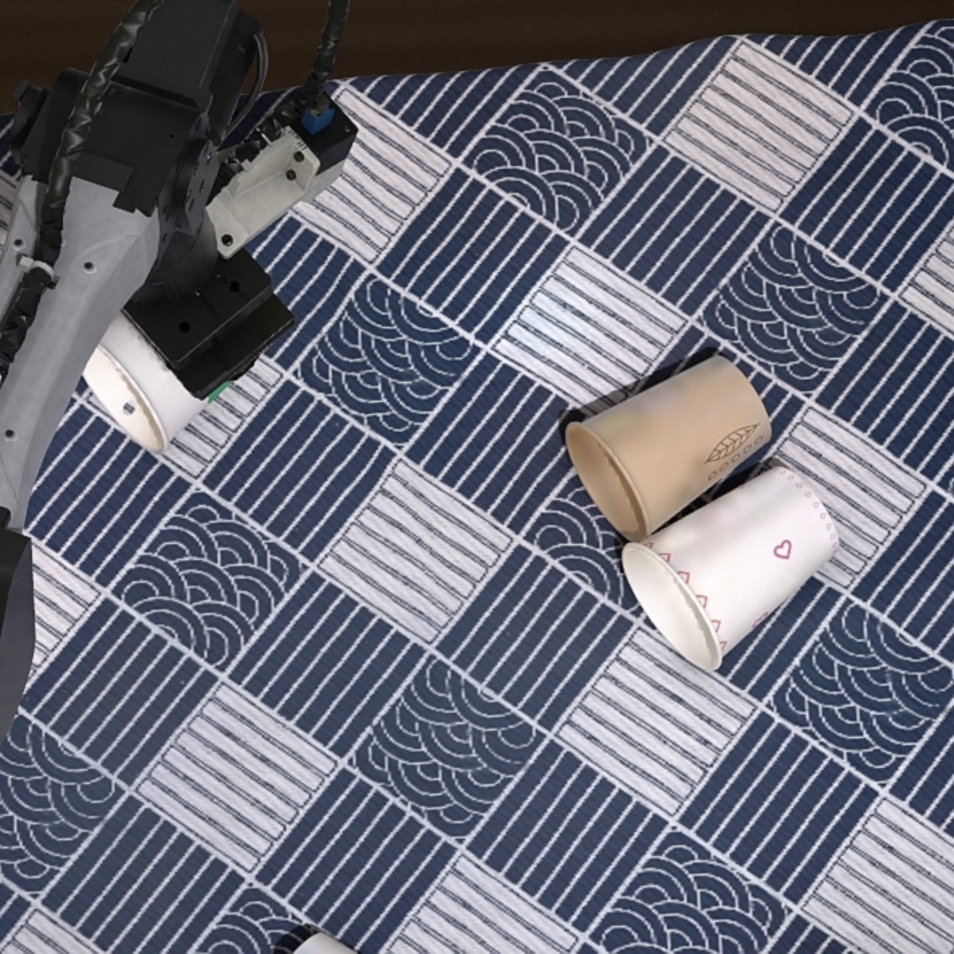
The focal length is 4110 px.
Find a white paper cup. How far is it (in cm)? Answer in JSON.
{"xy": [745, 537], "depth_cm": 207.3}
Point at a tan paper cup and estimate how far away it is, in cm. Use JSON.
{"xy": [639, 477], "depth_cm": 208.4}
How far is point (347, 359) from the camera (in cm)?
217.4
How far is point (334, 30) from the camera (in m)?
1.984
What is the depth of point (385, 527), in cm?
214.5
